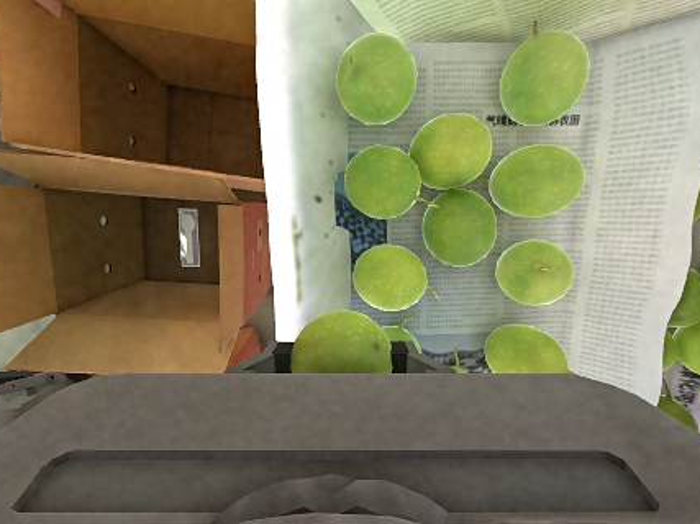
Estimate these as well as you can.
**What distance is the cardboard box at (x=18, y=230) from the camera at, in centimeters? Answer in JSON.**
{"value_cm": 33.4}

**How far back from the lens is the spot at (x=277, y=510), in centimeters? Answer in JSON.**
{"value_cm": 4.8}

**What's the camera's distance to the round green fruit at (x=528, y=280), in centimeters? Answer in JSON.**
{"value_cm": 21.4}

**Estimate depth: the spot at (x=277, y=415). In centimeters, please. Answer in JSON.**
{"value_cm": 8.7}

**what is distance of the spot at (x=36, y=120) to the camera
In centimeters, please. Answer in JSON.**
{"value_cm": 30.0}

**The spot at (x=33, y=492) — depth, in centimeters? Answer in JSON.**
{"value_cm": 6.4}

**For this image, is the spot at (x=79, y=179) less than 50 cm away from the camera? Answer in JSON.**
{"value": true}

